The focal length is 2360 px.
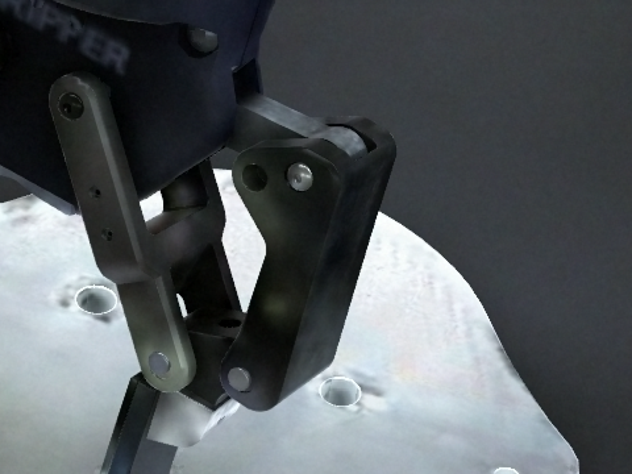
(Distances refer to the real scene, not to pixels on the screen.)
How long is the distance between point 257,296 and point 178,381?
0.095 feet

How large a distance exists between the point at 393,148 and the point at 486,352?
5.77 inches

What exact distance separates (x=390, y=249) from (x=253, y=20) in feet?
0.582

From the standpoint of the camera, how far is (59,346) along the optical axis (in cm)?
59.2

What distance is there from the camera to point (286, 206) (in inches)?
18.16

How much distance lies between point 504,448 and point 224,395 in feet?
0.371

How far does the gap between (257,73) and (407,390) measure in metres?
0.142

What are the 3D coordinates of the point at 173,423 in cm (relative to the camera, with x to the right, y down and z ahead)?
(-3.0, 3.9, 49.6)

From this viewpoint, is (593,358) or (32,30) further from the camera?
(593,358)

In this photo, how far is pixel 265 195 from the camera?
0.463 meters

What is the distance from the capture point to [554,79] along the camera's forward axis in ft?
2.424

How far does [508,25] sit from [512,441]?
211 mm

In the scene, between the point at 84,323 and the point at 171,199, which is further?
the point at 84,323

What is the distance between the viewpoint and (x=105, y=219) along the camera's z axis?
477 mm

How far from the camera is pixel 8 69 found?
1.596 feet

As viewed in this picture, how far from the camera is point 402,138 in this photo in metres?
0.706

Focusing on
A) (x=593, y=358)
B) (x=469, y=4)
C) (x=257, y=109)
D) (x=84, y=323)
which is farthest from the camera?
(x=469, y=4)

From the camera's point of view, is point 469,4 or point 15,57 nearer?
point 15,57

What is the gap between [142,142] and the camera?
47.6cm

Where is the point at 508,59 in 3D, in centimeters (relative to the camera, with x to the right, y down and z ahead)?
(6.1, -5.6, 74.4)

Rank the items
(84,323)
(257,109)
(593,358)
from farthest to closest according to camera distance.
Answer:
(593,358), (84,323), (257,109)

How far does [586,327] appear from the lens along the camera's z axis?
0.650 m

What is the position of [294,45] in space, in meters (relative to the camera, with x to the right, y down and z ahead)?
(-0.007, -0.060, 0.736)
